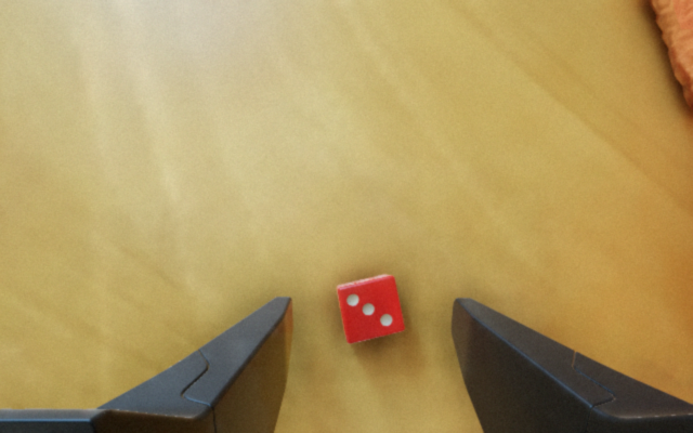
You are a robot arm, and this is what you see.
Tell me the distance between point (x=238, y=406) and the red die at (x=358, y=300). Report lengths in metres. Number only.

0.047

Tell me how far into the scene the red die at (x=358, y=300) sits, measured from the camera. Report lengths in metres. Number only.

0.106

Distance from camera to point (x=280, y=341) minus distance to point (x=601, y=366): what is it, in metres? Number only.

0.021

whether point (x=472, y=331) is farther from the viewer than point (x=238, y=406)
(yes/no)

yes

